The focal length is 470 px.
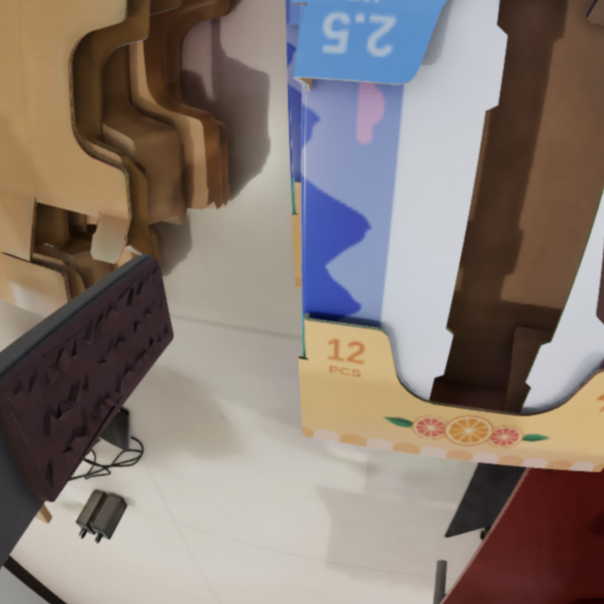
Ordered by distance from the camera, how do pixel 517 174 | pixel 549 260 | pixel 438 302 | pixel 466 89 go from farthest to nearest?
pixel 549 260
pixel 517 174
pixel 438 302
pixel 466 89

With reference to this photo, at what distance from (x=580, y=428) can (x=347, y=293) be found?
0.643 feet

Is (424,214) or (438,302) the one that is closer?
(424,214)

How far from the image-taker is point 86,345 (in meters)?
0.07

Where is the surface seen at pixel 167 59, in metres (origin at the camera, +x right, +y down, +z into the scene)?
(-0.148, -0.254, 0.445)

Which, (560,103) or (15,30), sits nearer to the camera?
(560,103)

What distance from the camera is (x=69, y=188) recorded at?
434 millimetres

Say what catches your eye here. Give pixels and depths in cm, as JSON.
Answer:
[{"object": "dark rectangular blocks", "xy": [109, 521], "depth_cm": 116.5}]

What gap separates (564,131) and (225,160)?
0.36 metres

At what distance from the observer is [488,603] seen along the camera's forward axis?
56.2cm

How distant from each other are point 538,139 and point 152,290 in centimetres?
27.8

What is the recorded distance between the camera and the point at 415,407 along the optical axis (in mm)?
317

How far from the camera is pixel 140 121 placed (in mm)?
427

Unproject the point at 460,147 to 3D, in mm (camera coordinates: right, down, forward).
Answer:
(76, -75, 212)

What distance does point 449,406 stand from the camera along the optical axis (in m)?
0.31

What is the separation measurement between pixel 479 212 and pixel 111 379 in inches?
11.69

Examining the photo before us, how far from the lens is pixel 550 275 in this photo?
1.078 feet

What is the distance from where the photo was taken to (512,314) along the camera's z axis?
1.174ft
